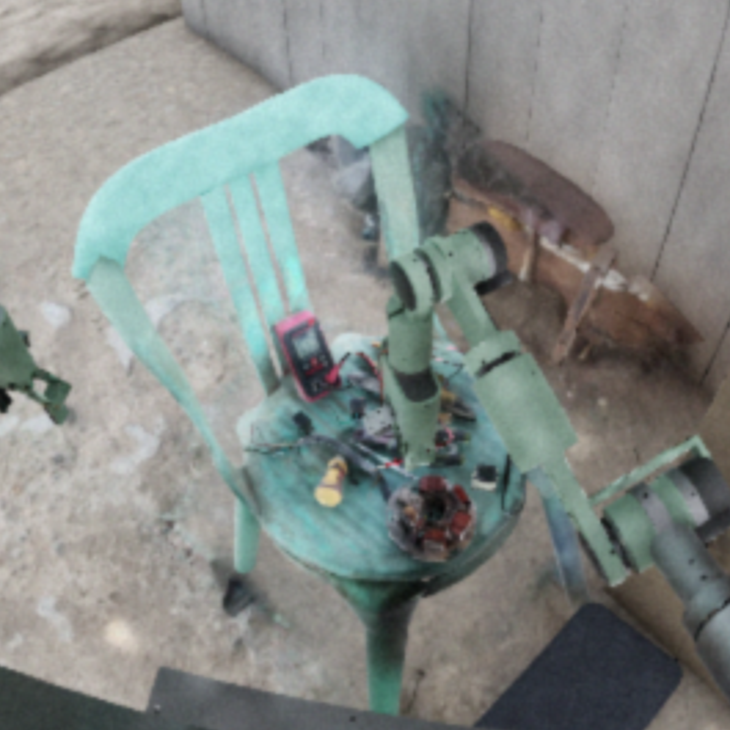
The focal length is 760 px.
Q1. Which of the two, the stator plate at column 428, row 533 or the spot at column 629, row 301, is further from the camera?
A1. the spot at column 629, row 301

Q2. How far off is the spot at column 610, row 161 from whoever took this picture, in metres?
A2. roughly 1.47 m

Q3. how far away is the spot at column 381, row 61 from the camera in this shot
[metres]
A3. roughly 1.92 m

